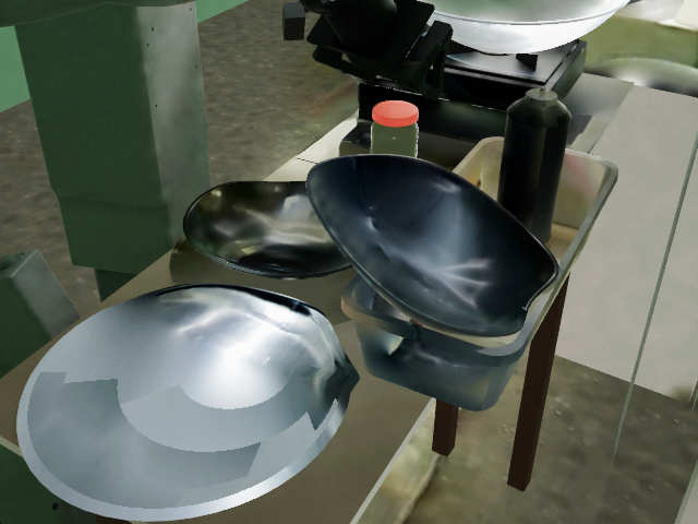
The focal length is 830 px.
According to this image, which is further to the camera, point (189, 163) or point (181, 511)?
point (189, 163)

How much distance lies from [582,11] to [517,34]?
21.9 cm

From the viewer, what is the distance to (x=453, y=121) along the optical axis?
3.701 ft

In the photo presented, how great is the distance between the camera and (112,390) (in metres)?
0.73

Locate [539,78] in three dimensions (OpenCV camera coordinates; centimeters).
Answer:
(26.8, -25.9, 116.5)

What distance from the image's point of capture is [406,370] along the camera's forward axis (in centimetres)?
72.6

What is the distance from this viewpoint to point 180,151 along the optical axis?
1.09 meters

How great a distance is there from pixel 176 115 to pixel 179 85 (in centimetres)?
3.8

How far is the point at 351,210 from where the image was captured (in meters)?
0.79

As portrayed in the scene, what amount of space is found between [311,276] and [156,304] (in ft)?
0.51

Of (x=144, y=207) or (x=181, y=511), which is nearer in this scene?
(x=181, y=511)

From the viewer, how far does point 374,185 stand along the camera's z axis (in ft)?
2.68

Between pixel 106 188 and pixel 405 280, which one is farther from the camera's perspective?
pixel 106 188

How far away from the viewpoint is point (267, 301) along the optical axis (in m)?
0.82

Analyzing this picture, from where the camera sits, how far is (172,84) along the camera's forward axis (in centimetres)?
104.1

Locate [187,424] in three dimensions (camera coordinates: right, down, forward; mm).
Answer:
(-138, 138, 702)

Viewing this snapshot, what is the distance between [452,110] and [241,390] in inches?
21.77

